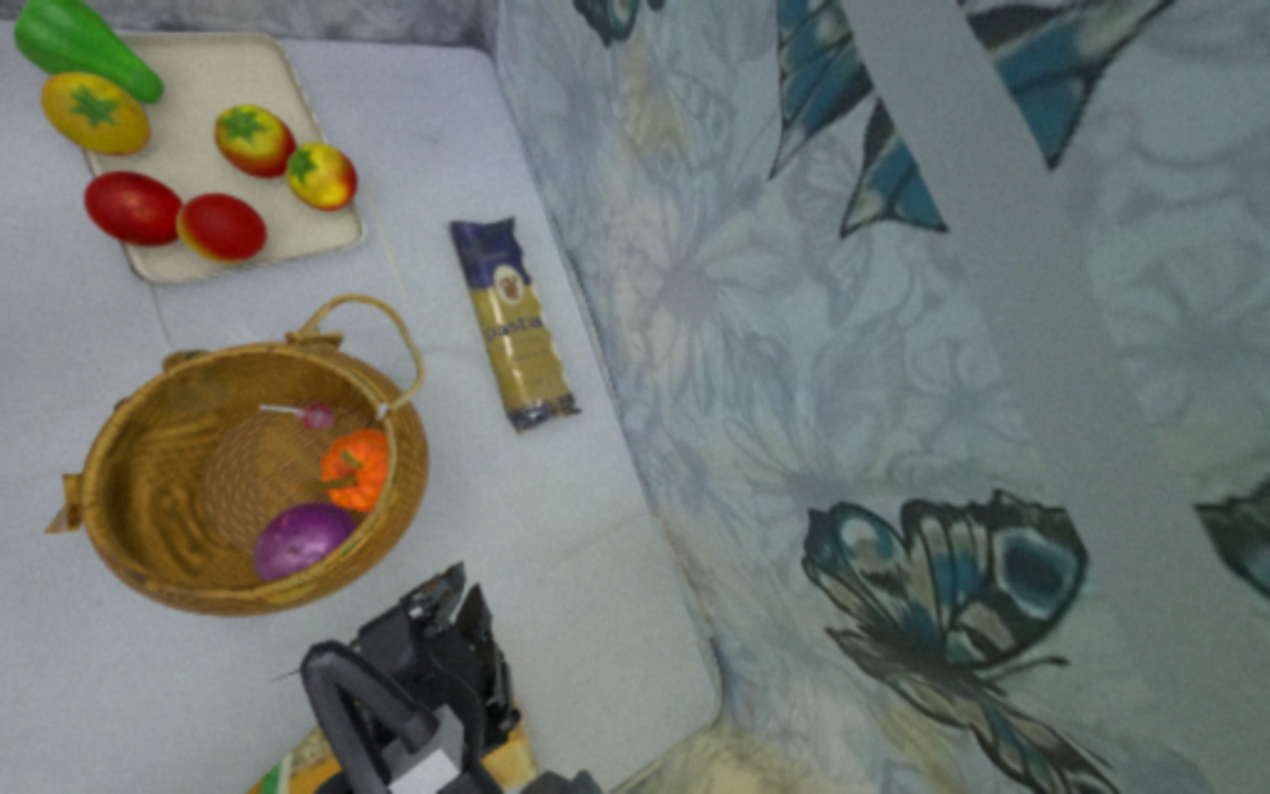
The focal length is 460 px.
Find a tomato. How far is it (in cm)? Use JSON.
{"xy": [100, 105], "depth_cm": 45.1}
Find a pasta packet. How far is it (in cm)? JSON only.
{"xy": [537, 395], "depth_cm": 57.8}
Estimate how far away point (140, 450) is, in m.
0.406
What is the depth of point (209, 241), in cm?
45.7
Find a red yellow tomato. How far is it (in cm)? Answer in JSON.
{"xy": [202, 222], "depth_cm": 44.8}
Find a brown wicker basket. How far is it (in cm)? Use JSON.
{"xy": [189, 514], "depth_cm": 43.5}
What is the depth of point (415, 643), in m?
0.209
